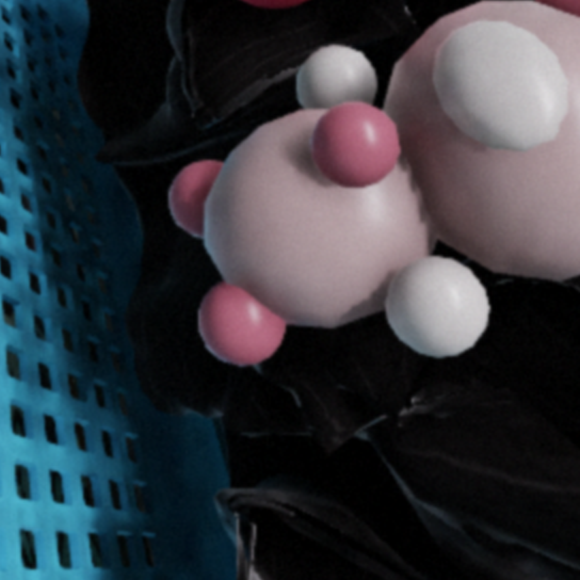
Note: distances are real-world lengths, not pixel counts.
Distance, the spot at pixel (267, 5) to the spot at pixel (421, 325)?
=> 3 in.
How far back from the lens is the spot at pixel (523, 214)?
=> 4 in.
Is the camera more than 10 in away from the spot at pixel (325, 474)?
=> No.
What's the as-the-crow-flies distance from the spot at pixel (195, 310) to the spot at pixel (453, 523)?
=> 2 in.
